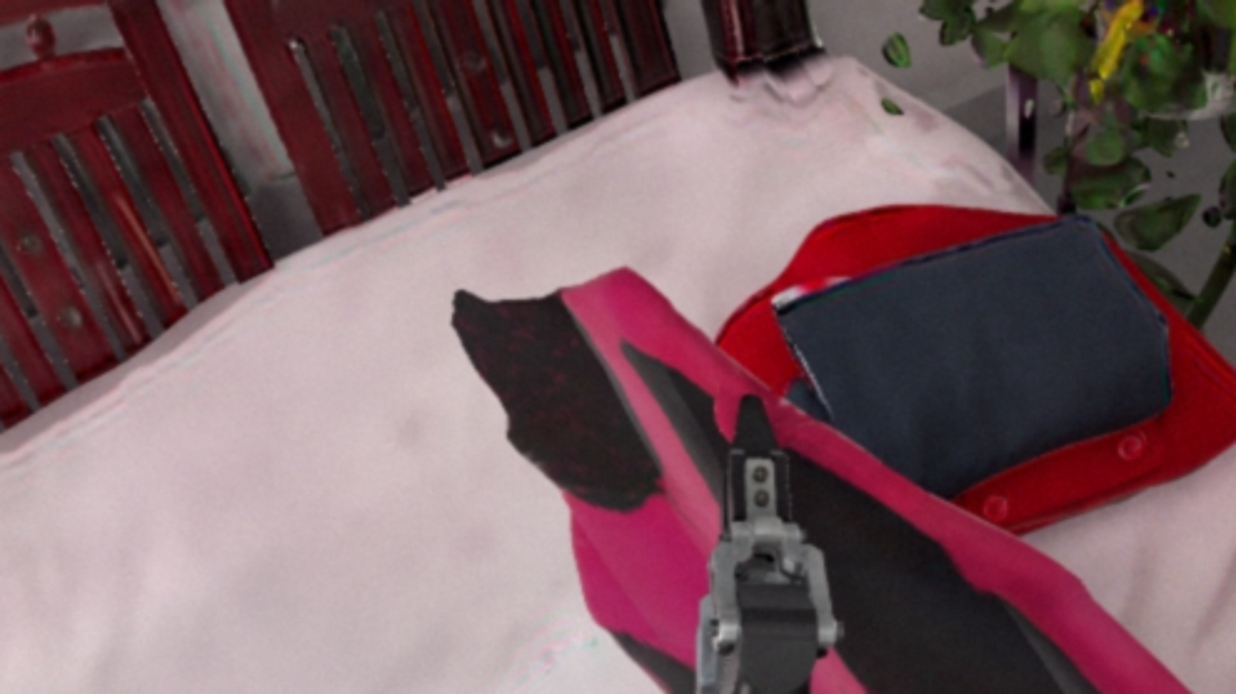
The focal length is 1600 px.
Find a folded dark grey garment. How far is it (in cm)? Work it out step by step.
Pixel: (892, 373)
Edges: (947, 247), (1004, 471)
Span in the image = √((1004 − 947)² + (471 − 247)²) = 231 px
Actual span ≈ 20.3 cm
Distance from the camera = focal length × actual span / span in the image = 1600 × 20.3 / 231 = 140.6 cm
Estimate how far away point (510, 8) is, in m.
1.686
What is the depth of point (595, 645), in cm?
140.0
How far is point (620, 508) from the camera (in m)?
0.819
